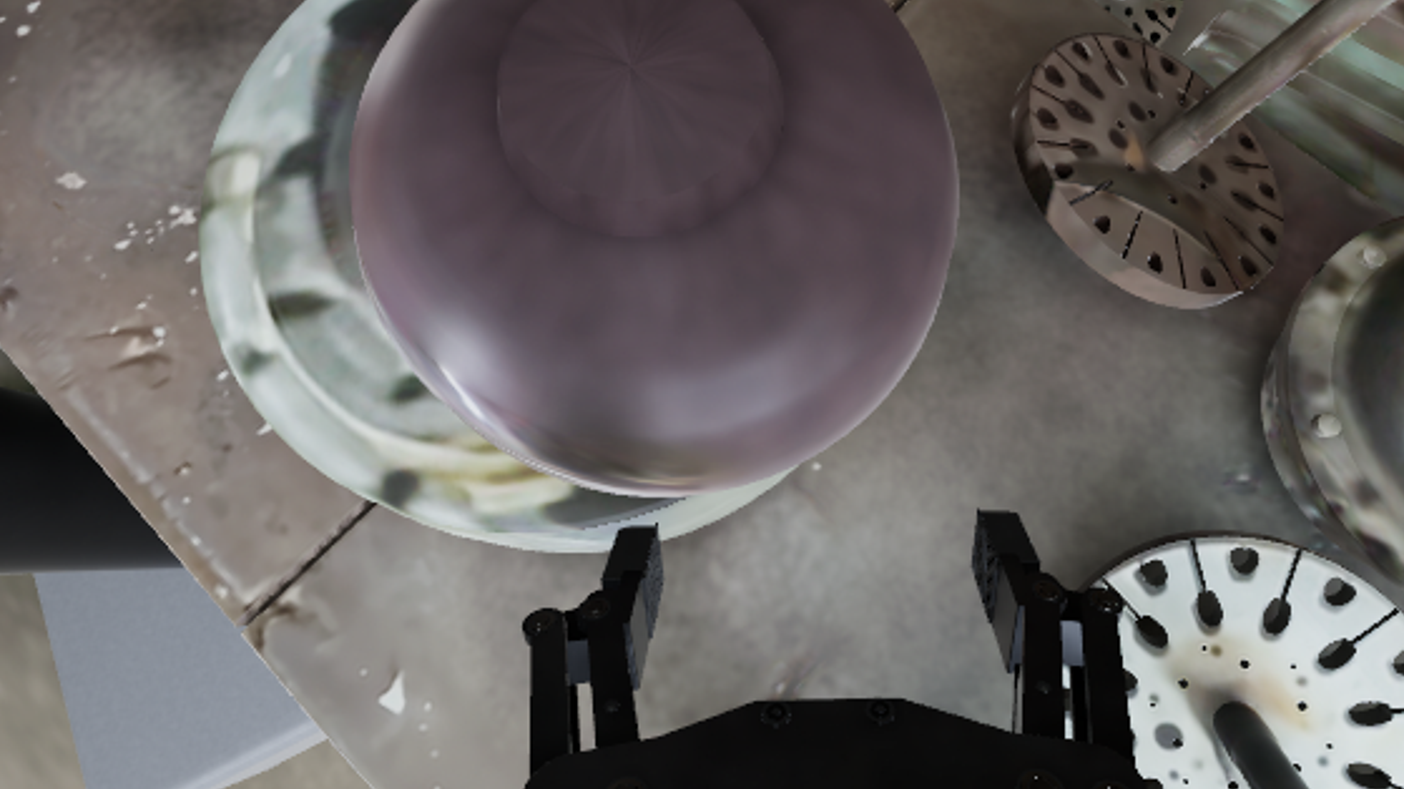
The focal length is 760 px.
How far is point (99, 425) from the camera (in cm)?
33.7
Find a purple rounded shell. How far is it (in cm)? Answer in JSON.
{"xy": [599, 141], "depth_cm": 17.5}
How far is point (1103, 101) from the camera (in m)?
0.34
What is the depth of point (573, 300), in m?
0.18
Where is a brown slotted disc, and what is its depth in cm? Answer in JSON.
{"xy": [1196, 227], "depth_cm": 32.6}
